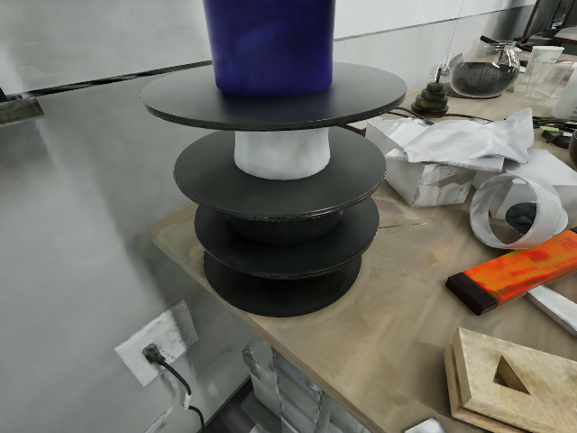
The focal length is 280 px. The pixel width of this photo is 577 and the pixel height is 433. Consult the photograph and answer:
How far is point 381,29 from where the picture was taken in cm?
70.8

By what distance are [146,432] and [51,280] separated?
47.8cm

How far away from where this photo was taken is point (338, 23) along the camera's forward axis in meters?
0.576

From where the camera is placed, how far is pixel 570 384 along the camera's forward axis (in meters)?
0.195

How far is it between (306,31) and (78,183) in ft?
1.035

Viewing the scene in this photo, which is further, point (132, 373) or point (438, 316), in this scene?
point (132, 373)

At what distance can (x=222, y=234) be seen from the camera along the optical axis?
280mm

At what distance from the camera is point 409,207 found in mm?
440

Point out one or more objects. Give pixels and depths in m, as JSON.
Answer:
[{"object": "white plastic bag", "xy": [464, 141], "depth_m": 0.417}, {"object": "glass pot", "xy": [483, 62], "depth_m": 0.826}, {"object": "filament spool", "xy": [321, 244], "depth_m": 0.268}]

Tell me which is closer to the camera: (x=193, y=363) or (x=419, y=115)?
(x=193, y=363)

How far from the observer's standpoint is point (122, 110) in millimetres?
340

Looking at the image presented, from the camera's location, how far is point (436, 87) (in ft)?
2.407

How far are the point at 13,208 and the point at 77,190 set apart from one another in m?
0.059

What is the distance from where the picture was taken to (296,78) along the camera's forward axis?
18.7 cm

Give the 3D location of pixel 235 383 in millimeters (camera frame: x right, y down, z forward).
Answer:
(-162, 514, 866)

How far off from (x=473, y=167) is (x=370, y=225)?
0.194 metres

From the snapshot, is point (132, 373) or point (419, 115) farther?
point (419, 115)

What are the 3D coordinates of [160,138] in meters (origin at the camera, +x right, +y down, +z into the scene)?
(-0.176, -0.108, 0.389)
